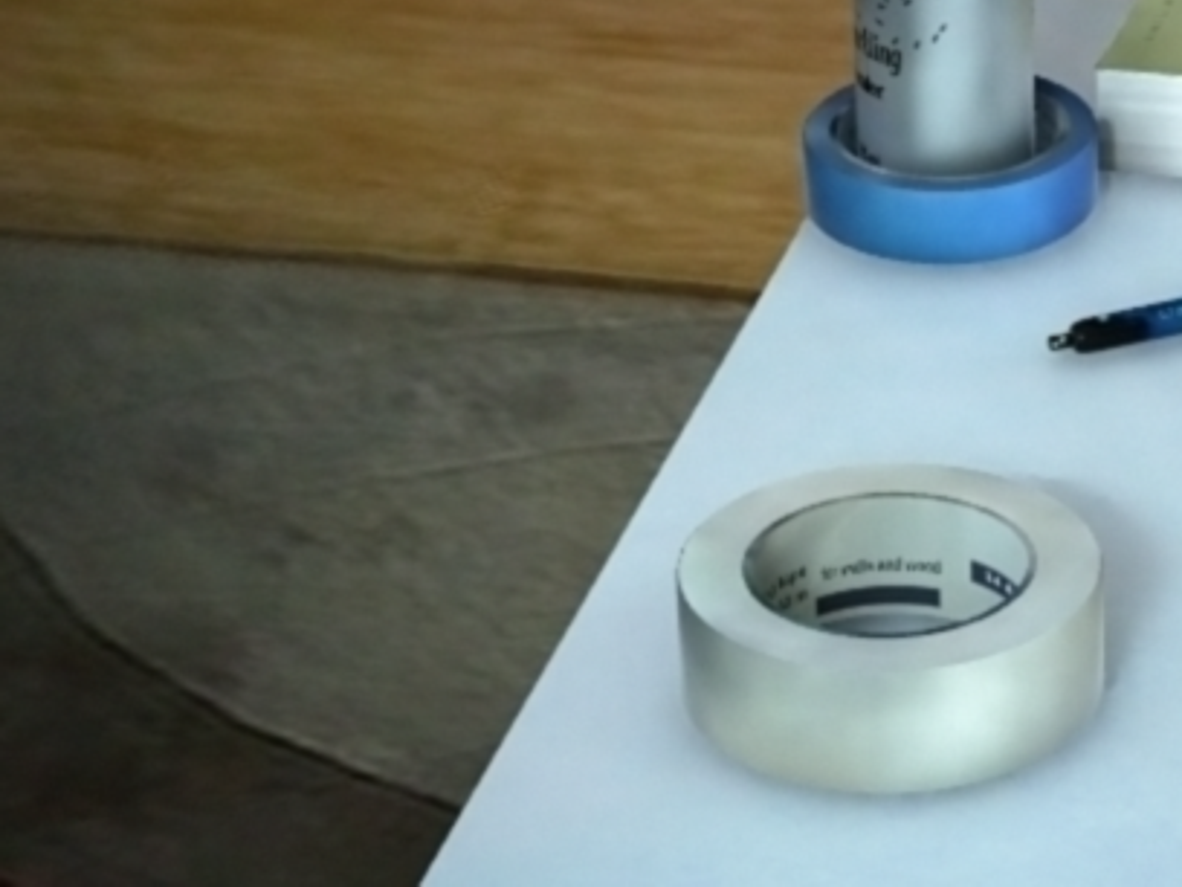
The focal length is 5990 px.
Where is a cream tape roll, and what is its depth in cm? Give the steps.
Pixel: (937, 517)
Opposite edges: (677, 629), (1103, 629)
Apparent size = 1103 - 677 = 426 px
Actual size ≈ 11.5 cm
Depth = focal length × actual size / apparent size = 5990 × 11.5 / 426 = 161.7 cm
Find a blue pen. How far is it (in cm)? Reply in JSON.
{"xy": [1111, 334], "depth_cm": 182.0}
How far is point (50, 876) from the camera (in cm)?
231.5
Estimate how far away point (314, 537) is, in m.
2.548
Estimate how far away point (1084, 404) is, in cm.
179.5
